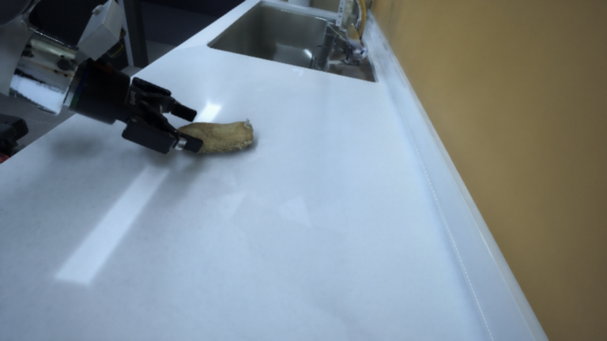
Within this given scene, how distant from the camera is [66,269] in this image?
0.969 ft

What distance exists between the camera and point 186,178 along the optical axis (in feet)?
1.39

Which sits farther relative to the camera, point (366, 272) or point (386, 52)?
point (386, 52)

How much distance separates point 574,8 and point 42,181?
637 millimetres

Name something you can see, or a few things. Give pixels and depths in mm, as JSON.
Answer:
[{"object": "chrome faucet", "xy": [356, 36], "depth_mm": 887}]

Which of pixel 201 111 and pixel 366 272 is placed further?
pixel 201 111

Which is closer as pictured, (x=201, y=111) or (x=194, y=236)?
(x=194, y=236)

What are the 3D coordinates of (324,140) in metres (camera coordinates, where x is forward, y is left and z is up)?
(0.572, -0.040, 0.058)

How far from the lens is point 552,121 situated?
0.31 metres

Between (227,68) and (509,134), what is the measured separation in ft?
2.06

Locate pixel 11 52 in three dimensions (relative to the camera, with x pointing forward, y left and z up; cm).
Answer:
(31.7, 30.7, 12.4)

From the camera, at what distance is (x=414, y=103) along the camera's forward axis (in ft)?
2.21

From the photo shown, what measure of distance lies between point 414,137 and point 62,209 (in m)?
0.60

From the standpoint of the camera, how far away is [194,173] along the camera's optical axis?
1.429 feet

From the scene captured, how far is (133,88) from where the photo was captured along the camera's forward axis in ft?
1.45

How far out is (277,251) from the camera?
1.167ft

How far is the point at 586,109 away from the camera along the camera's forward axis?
0.28 m

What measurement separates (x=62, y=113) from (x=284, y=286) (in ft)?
7.37
